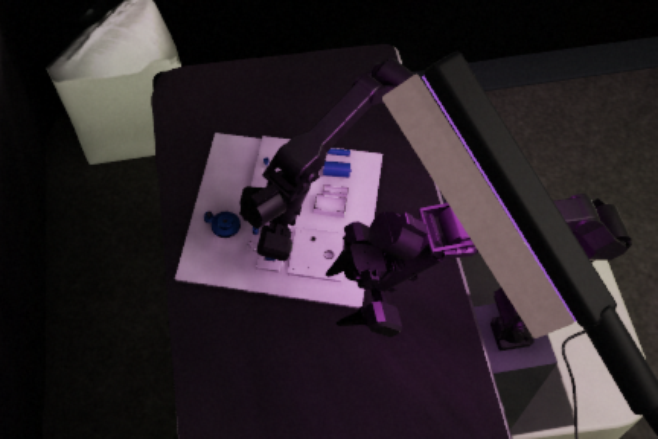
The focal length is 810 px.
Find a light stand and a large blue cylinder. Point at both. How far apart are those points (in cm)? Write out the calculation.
Light stand: pixel (561, 269), depth ≈ 96.7 cm
Large blue cylinder: pixel (340, 171), depth ≈ 174.7 cm
Gap in the image plane ≈ 25.3 cm
Depth gap = 174.7 - 96.7 = 78.0 cm
Total distance = √(gap in the image plane² + depth gap²) = √(25.3² + 78.0²) = 82.0 cm
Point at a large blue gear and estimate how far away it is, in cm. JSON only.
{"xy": [235, 224], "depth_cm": 170.4}
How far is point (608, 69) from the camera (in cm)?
300.8
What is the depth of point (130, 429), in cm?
236.0
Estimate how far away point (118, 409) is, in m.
2.393
